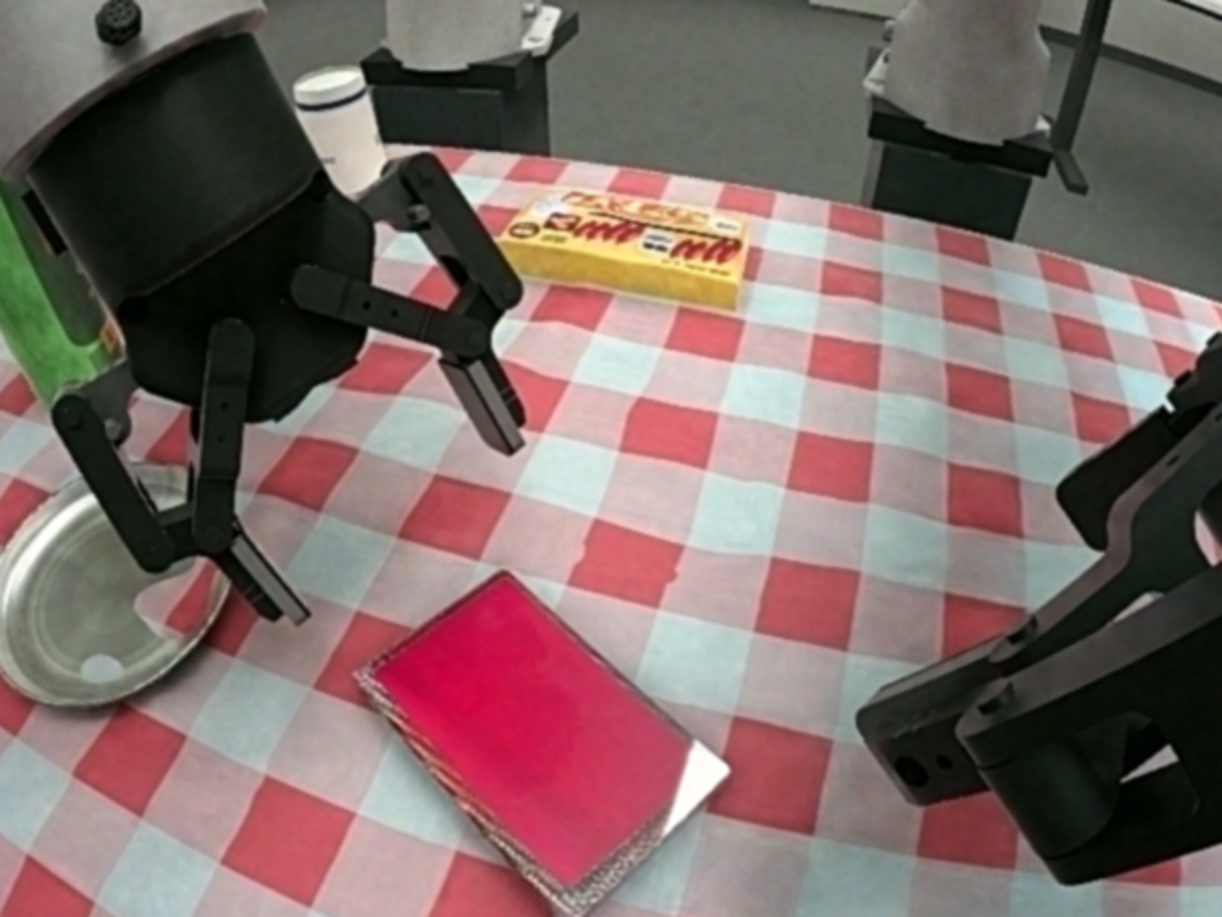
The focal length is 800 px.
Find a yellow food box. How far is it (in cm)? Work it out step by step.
Location: (591, 223)
Edges: (510, 225), (744, 265)
Size in the image = sqrt((744 - 510)^2 + (265 - 225)^2) = 237 px
Physical size ≈ 14.7 cm
Distance from the camera = focal length * physical size / size in the image = 800 * 14.7 / 237 = 49.6 cm
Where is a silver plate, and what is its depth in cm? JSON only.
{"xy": [43, 628], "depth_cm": 30.9}
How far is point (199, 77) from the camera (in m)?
0.163
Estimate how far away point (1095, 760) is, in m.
0.072
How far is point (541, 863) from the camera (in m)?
0.238
